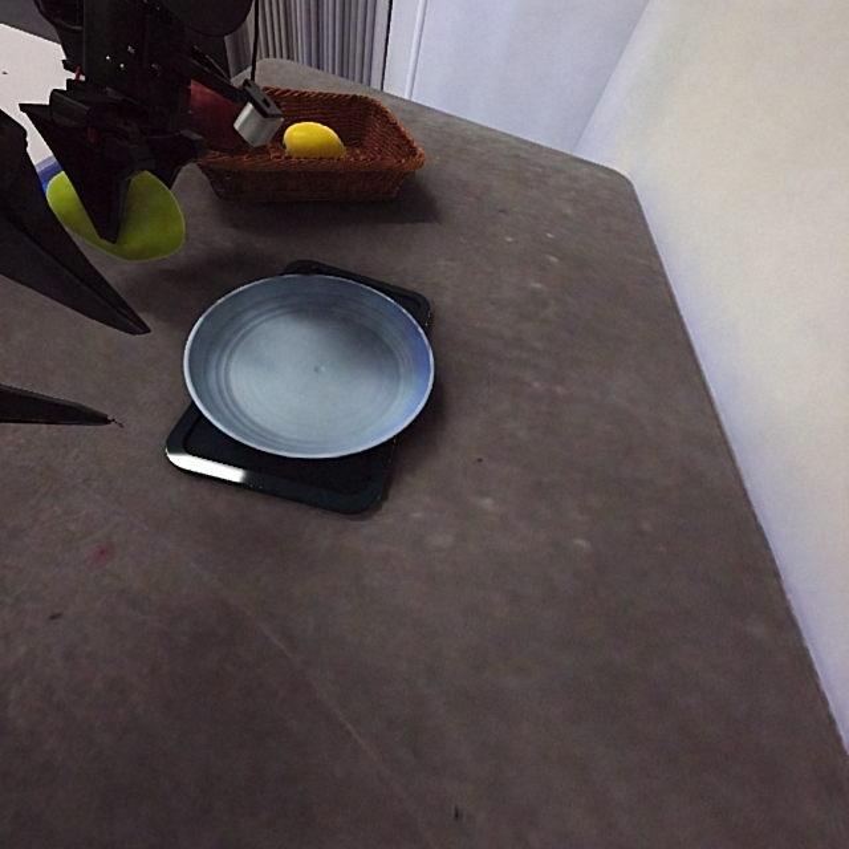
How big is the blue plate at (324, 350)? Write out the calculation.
Real span: about 19.9 cm
Edge pixels: (184, 366), (433, 366)
Apparent span = 433 - 184 = 249 px
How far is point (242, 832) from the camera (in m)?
0.19
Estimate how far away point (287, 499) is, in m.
0.28
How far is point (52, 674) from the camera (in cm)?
20.3
